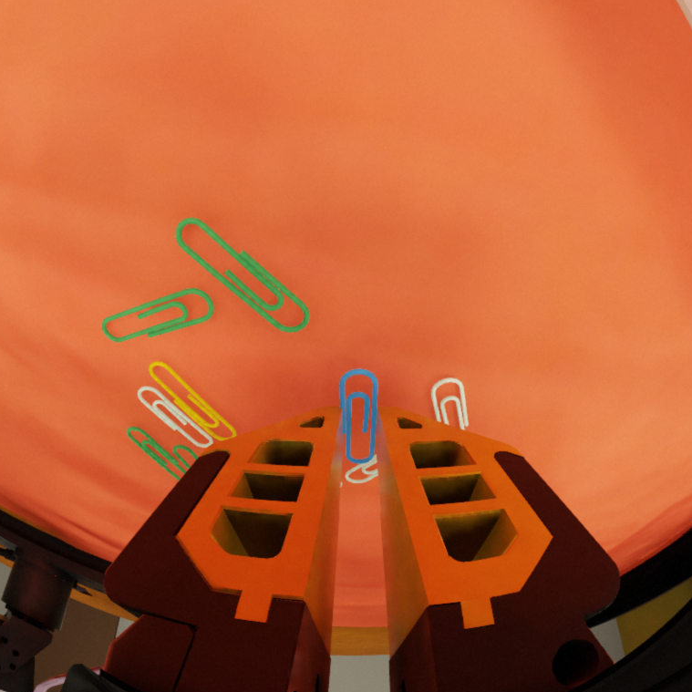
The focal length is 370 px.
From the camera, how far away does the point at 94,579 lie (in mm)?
220

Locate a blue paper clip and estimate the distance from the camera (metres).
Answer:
[348, 449], 0.099 metres

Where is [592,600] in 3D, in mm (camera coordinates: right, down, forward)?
(29, 31, 30)

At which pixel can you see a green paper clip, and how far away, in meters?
(255, 270), 0.073 meters

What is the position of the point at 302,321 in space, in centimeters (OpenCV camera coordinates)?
(-1.0, -0.5, 8.0)

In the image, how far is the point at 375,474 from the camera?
0.388ft

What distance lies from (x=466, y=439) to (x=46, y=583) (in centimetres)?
37.0

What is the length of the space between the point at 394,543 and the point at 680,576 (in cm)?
49.9

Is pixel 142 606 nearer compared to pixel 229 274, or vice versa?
pixel 142 606

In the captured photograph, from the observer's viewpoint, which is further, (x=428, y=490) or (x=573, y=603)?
(x=428, y=490)

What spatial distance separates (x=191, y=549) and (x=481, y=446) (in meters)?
0.055

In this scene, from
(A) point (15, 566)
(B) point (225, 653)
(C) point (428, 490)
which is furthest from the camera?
(A) point (15, 566)

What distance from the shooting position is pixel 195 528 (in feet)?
0.148

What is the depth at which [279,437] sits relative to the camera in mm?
75

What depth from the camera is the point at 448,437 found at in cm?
7.3

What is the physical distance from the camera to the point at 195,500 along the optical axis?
0.052 m

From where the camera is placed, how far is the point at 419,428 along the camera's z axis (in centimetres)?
7.8

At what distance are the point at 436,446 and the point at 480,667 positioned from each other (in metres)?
0.048

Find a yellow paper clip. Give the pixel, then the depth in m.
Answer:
[201,423], 0.104 m

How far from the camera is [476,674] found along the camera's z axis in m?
0.026
